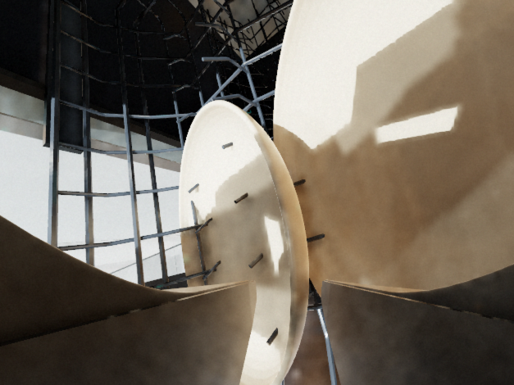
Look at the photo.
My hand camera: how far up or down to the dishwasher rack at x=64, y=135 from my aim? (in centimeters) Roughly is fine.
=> Up 6 cm
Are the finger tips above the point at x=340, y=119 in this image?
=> No
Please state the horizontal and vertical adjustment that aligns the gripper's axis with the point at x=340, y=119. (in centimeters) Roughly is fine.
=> Right 3 cm / up 8 cm
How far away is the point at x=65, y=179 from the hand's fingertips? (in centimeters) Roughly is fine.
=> ~35 cm
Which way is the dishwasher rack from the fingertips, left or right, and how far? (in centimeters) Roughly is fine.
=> Left 22 cm
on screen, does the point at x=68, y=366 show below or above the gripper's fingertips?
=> Below
